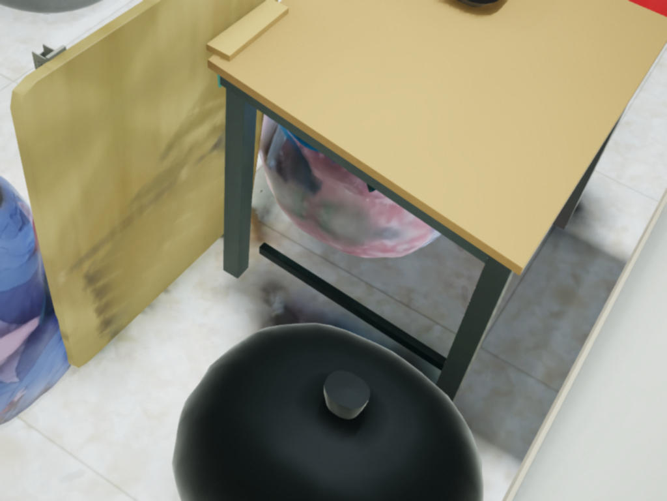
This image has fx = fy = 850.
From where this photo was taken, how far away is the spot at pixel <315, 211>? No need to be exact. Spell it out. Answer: one hundred fifty-eight centimetres
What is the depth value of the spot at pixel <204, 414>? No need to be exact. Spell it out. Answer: one hundred seventeen centimetres
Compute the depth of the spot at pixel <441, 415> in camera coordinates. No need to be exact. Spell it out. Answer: one hundred seventeen centimetres
